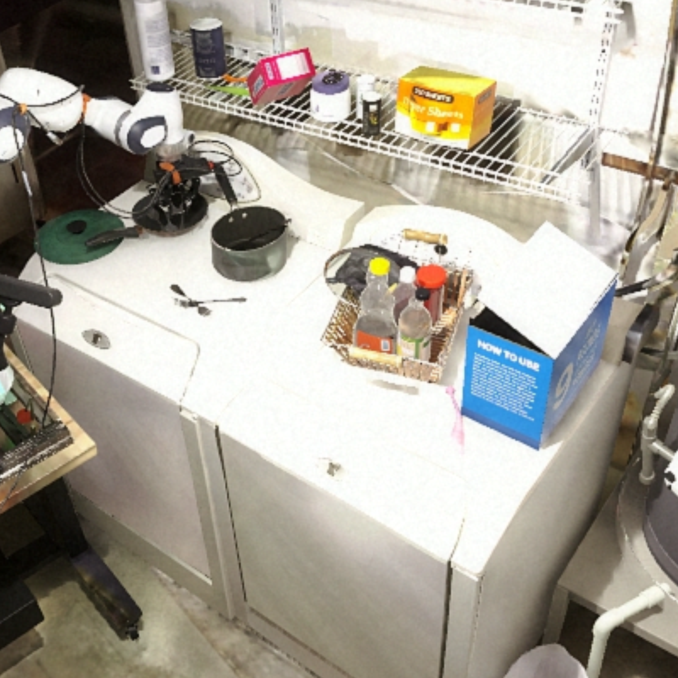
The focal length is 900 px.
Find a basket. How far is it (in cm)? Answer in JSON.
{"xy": [356, 353], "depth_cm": 173.1}
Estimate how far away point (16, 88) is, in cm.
176.6
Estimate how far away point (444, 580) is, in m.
1.667
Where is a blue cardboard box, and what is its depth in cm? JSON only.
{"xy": [527, 387], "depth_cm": 161.3}
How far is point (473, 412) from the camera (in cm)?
174.4
